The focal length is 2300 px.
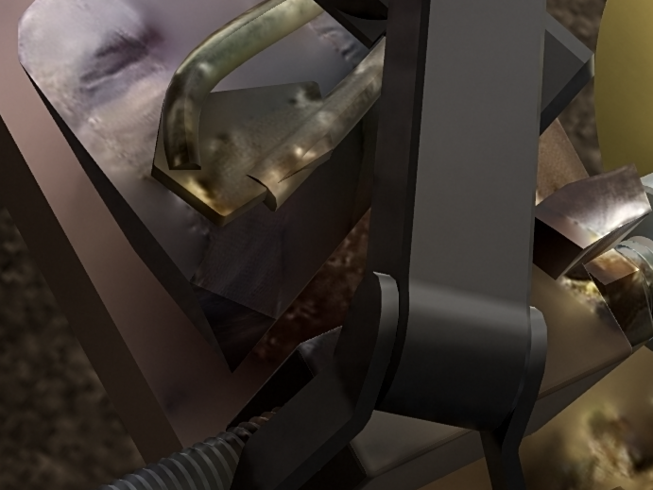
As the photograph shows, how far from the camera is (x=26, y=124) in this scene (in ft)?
3.630

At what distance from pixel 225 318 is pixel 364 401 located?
391 millimetres

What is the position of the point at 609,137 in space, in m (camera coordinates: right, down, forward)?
(0.156, -0.060, 1.270)

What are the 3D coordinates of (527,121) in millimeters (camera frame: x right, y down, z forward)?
(57, -35, 656)

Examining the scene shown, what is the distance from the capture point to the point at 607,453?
1138 millimetres

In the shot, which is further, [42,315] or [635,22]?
[42,315]

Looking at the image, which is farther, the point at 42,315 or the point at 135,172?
the point at 42,315

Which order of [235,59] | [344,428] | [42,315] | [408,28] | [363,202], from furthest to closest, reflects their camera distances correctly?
[42,315] > [363,202] > [235,59] > [408,28] > [344,428]

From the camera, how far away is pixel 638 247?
3.547 feet

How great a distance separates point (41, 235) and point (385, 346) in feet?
1.716

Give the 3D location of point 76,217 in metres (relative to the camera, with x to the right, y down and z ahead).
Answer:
(-0.119, -0.013, 1.095)

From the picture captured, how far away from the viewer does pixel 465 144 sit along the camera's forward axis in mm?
646

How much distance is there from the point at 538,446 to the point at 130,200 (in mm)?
288

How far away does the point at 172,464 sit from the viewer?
95.9 cm

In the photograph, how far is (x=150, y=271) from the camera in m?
1.097

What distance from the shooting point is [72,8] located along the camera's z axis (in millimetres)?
963

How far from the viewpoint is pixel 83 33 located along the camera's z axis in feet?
3.149

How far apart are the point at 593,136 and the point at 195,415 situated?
0.637 meters

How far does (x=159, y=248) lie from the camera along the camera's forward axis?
0.958 metres

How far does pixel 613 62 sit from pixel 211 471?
1.298ft

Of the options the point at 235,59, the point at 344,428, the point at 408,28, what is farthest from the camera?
the point at 235,59

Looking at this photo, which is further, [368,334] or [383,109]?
[383,109]

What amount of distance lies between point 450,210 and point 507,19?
6.6 cm
